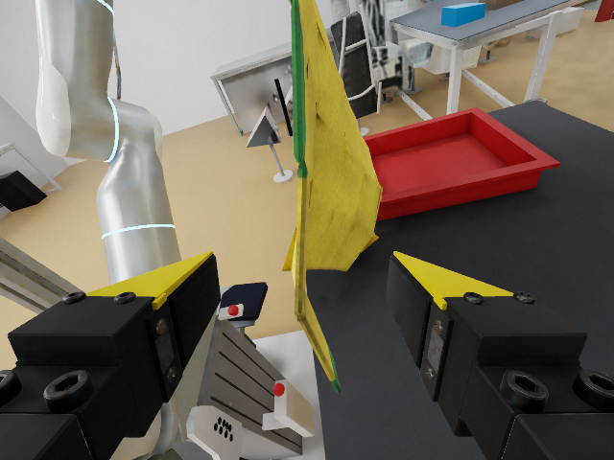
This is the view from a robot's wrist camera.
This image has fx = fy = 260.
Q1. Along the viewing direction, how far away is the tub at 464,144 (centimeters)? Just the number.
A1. 65.1

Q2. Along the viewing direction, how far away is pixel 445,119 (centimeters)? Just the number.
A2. 65.8

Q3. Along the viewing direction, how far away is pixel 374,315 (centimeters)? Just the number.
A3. 40.3

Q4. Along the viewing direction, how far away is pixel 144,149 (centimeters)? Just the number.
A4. 51.5

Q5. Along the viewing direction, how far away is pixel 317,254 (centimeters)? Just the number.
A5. 30.3

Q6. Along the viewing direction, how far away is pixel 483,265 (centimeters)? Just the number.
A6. 41.3

